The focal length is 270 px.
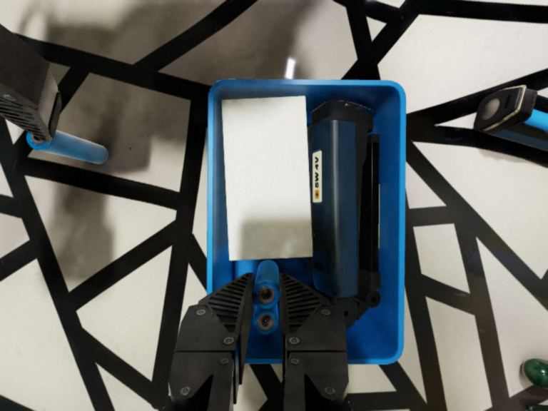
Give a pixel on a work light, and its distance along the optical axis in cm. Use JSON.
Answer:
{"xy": [509, 123], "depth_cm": 22.8}

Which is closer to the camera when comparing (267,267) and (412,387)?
(267,267)

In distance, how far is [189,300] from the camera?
10.22 inches

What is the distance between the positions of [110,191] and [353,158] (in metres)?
0.23

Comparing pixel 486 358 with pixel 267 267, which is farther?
pixel 486 358

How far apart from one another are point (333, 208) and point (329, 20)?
197 mm

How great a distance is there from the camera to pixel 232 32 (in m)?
0.26

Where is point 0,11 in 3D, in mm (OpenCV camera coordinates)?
(-266, -188, 258)

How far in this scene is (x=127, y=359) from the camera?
260 mm

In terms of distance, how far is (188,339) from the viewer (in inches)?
4.39

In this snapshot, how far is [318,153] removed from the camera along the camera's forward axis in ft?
0.65

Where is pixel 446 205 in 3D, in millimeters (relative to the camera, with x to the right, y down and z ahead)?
(169, 0, 260)

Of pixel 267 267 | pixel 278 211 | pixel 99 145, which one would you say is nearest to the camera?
pixel 278 211

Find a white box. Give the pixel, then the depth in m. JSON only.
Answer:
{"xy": [274, 179], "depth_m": 0.182}

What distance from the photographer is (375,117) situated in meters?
0.21

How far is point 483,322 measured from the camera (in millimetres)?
260

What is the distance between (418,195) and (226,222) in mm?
186

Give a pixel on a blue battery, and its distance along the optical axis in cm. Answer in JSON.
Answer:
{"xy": [270, 291], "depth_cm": 17.1}

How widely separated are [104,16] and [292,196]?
0.26 metres

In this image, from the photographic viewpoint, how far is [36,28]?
258 mm
